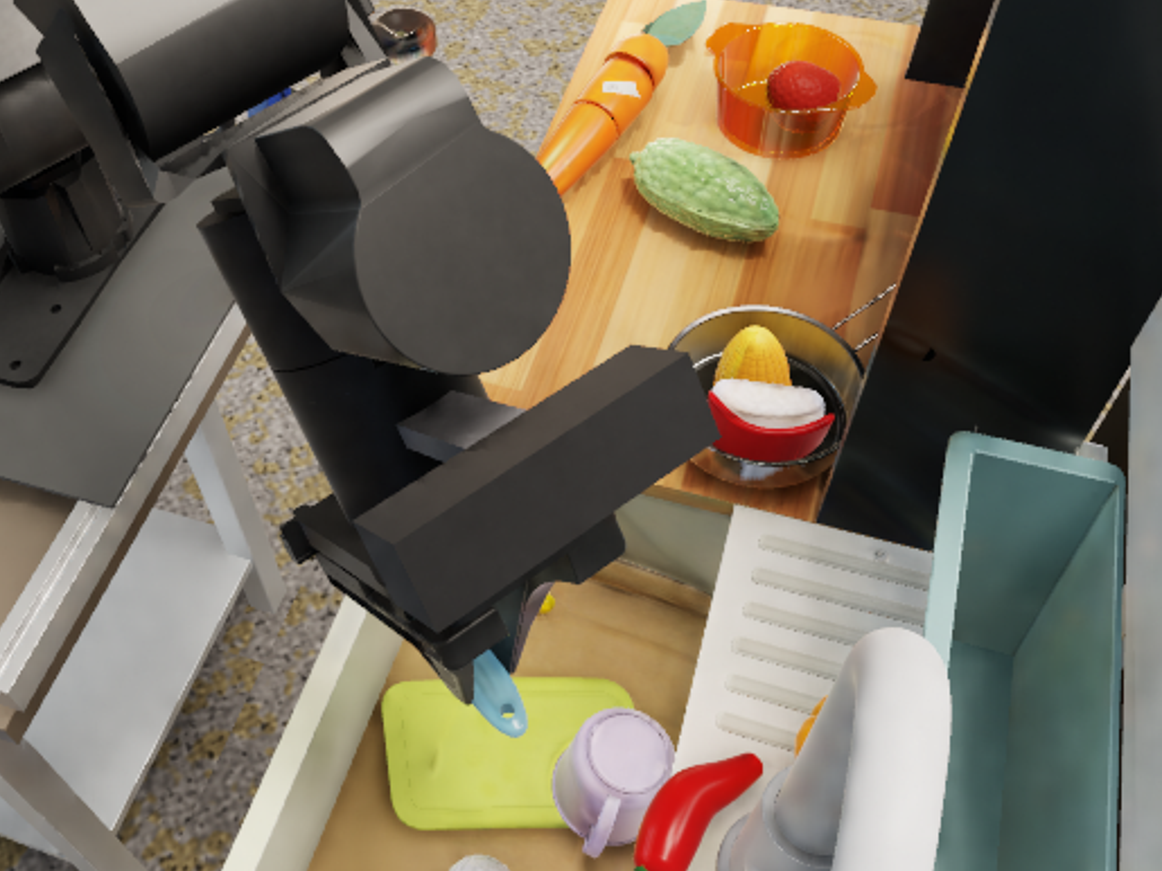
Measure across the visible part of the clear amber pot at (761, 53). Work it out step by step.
Physical size: about 8.7 cm
Edges: (715, 91), (874, 91)
Size in pixels = 874 - 715 = 159 px
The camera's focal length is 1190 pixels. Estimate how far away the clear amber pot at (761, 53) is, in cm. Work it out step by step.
Distance from the camera = focal length * physical size / size in pixels = 1190 * 8.7 / 159 = 65.1 cm
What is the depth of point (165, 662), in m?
0.996
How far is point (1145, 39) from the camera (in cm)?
32.1
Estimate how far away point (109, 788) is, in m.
0.933
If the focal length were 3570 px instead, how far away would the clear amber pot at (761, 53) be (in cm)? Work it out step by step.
Distance from the camera = focal length * physical size / size in pixels = 3570 * 8.7 / 159 = 195.3 cm
